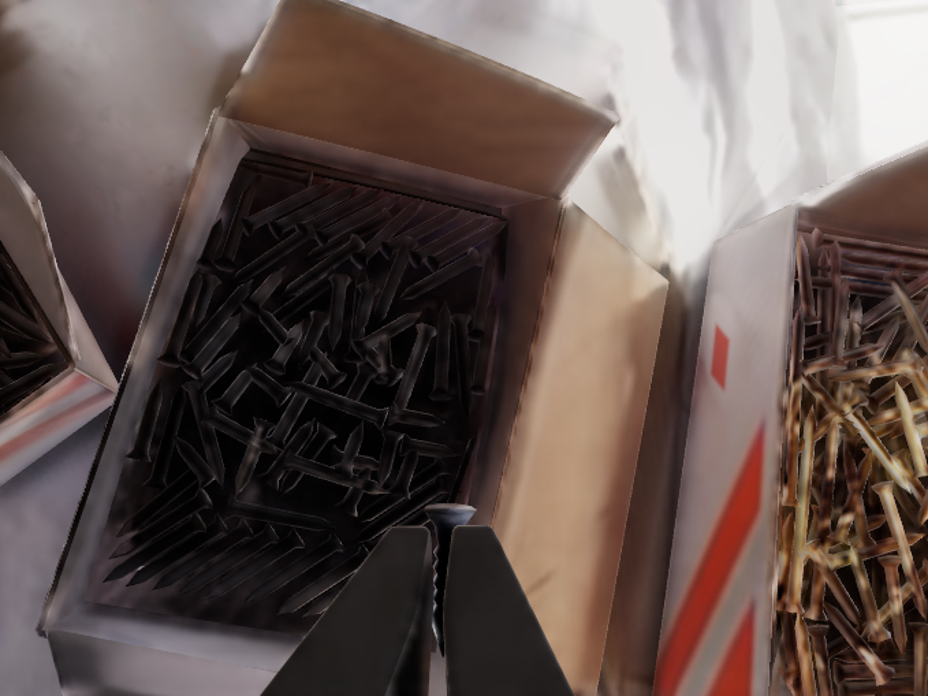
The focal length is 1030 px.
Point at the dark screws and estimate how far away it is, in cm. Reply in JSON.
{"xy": [297, 425], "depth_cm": 23.1}
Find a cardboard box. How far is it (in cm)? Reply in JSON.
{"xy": [21, 250], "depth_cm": 18.4}
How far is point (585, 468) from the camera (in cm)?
24.1
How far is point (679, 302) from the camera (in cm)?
28.5
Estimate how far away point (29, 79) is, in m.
0.263
